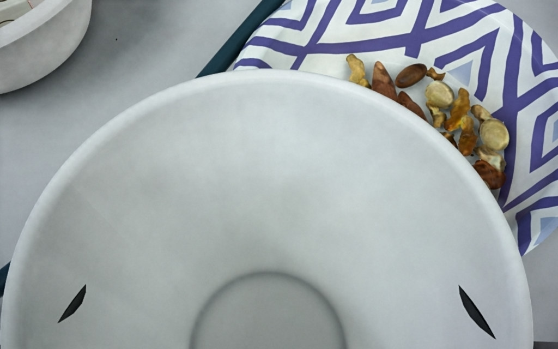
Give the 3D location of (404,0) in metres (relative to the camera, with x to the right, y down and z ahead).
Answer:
(0.060, -0.084, 0.224)

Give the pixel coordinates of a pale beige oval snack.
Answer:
(489, 137)

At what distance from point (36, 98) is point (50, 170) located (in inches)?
1.75

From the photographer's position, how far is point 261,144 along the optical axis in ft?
0.382

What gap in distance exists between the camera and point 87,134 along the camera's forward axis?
22.7cm

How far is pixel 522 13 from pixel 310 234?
20.5cm

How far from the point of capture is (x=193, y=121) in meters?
0.103

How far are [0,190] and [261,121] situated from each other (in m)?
0.163

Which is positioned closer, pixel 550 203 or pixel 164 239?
pixel 164 239

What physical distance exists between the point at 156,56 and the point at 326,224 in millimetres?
155

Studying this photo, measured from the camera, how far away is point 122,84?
241mm

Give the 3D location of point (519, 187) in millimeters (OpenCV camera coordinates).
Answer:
(101, 5, 195)

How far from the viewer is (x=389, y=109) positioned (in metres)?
0.096

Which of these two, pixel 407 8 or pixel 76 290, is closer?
pixel 76 290

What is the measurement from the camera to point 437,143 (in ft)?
0.303

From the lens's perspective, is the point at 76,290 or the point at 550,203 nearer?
the point at 76,290

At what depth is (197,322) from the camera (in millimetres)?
177

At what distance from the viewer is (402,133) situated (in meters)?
0.097
